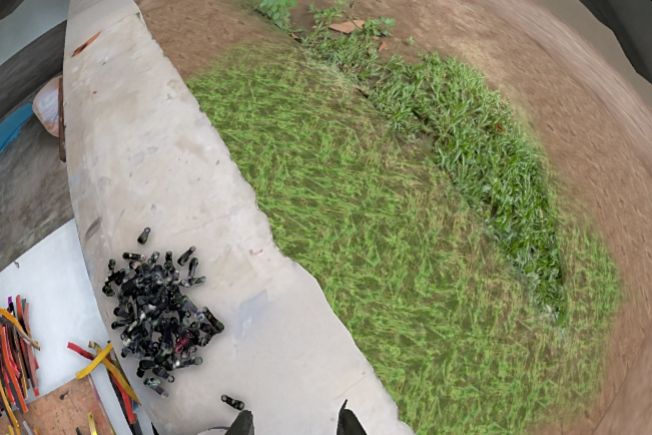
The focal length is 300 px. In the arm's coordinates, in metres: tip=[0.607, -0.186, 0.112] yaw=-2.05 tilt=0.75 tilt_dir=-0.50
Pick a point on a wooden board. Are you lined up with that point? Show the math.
Wooden board: at (79, 399)
Where the gripper would land if it went straight down: (296, 387)
Gap right in the picture ≈ -0.295 m
Gap up in the picture ≈ -0.062 m
Picture right, in the arm's axes = (cos(yaw), sin(yaw)) = (cos(-2.05), sin(-2.05)) = (-0.461, -0.887)
Picture up, in the arm's axes = (-sin(yaw), cos(yaw)) = (0.887, -0.461)
Move = gap right × picture right + gap up × picture up = -0.295 × (-0.461, -0.887) + (-0.062) × (0.887, -0.461) = (0.081, 0.290) m
Target = tip + move = (0.607, -0.186) + (0.081, 0.290) = (0.688, 0.104) m
Length of the move = √(0.081² + 0.290²) = 0.301 m
Lined up (within 0.02 m)? 0.301 ≥ 0.02, so no
